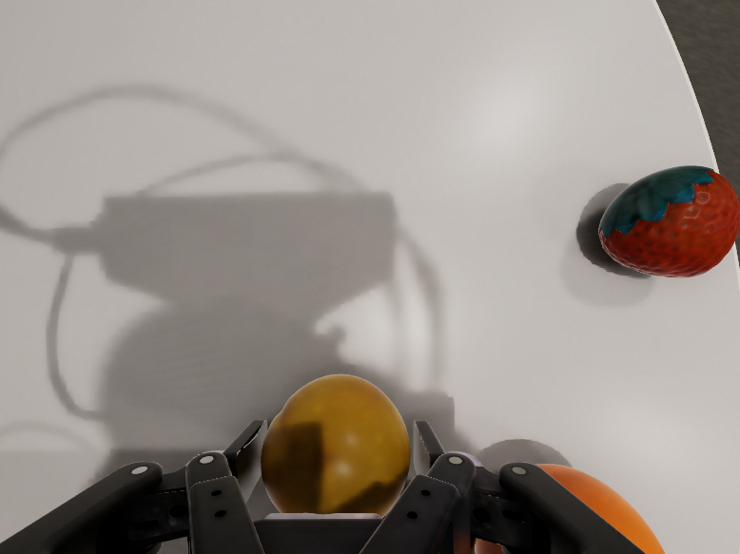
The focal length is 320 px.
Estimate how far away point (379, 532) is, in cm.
6.6
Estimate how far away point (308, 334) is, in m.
0.162
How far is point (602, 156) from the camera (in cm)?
16.2
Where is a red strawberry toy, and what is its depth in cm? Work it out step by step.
Location: (699, 230)
Endpoints: (669, 168), (669, 277)
Size in the image = 277 - 168 = 109 px
True size ≈ 4.6 cm
Distance = focal length × true size / size in the image = 320 × 4.6 / 109 = 13.5 cm
